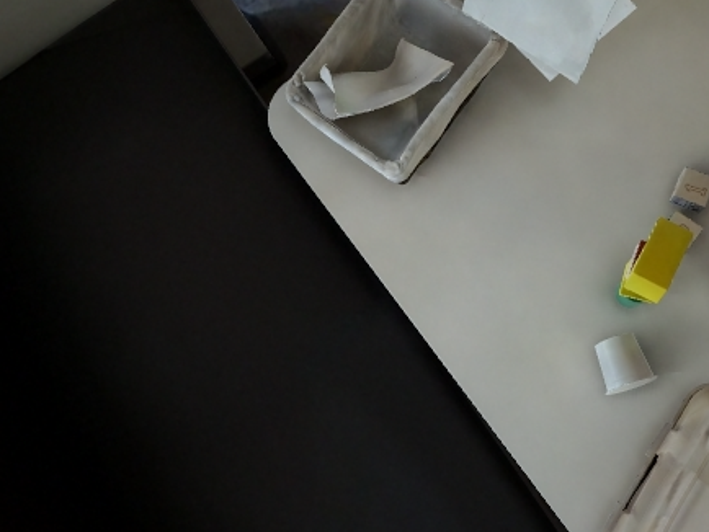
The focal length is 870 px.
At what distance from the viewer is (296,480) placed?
43.84 inches

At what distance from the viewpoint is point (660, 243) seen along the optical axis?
66.8cm

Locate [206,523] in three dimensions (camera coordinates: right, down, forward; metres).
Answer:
(-0.186, 0.324, 1.126)

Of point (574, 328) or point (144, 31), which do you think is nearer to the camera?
point (574, 328)

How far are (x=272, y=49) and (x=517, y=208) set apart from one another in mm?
985

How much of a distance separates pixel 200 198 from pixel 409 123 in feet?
1.36

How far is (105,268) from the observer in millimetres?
1201

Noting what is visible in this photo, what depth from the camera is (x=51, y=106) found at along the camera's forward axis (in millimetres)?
1256

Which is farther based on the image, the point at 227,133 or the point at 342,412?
the point at 227,133

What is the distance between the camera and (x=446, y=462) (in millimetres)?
1086

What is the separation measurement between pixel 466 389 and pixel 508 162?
22.9 cm

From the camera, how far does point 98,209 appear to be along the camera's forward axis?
121.7 centimetres

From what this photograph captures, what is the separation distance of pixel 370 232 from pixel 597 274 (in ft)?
0.75

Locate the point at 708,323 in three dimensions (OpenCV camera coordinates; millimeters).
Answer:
(333, 55, 806)

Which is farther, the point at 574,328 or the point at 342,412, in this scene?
the point at 342,412

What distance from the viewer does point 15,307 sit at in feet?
4.00

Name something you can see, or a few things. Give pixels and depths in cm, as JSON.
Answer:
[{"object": "small white cylinder", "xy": [619, 353], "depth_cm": 77.9}, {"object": "yellow block", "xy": [665, 258], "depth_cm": 66.2}]

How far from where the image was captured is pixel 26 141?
125.4 cm
